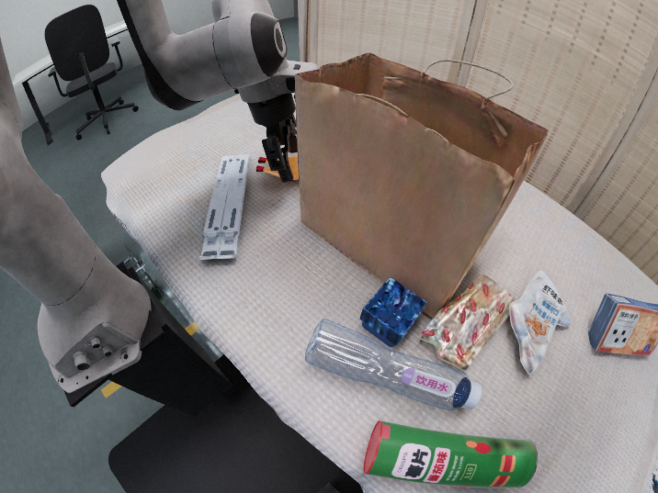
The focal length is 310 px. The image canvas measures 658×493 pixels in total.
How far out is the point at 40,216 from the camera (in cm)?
20.0

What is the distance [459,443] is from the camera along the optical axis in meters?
0.275

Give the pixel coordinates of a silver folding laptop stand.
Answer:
(232, 196)

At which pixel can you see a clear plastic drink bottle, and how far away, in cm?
[390,372], 33.7 cm

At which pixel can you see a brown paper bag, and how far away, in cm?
[379, 165], 33.7 cm

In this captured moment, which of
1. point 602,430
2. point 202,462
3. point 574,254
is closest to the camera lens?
point 602,430

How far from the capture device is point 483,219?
278mm

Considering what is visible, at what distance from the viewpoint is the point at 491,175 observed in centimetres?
24.7

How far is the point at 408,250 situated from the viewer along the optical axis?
15.01 inches

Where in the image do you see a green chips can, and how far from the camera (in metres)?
[398,450], 0.270 metres

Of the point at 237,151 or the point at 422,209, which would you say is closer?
the point at 422,209

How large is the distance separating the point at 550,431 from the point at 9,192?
65.6 centimetres

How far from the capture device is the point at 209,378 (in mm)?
627

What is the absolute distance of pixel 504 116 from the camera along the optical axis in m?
0.324

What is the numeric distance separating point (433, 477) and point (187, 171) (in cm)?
69.1

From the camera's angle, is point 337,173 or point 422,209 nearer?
point 422,209

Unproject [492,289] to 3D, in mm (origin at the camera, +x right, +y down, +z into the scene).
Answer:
(240, 64, 412)

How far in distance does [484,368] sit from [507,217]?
333 millimetres

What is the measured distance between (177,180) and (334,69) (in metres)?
0.411

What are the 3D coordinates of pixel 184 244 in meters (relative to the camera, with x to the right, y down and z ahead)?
(-0.250, -0.002, 0.498)

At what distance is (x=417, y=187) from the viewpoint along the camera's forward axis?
0.312m
